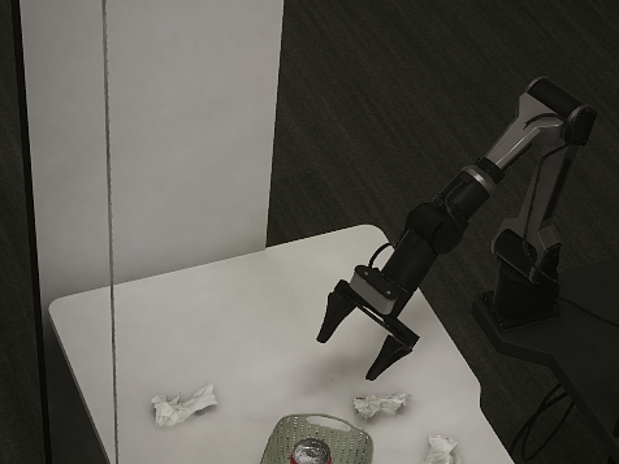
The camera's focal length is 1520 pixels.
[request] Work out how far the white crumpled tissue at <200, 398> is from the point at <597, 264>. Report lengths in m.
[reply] 0.74
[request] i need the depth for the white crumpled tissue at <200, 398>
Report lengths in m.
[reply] 2.31
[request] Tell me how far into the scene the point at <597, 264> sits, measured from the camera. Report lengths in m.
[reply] 2.59
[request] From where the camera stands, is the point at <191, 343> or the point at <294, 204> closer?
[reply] point at <191, 343>
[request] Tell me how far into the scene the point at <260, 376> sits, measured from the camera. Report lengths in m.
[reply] 2.38
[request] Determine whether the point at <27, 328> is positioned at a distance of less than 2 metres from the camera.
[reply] No
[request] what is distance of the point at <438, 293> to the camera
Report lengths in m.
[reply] 3.59
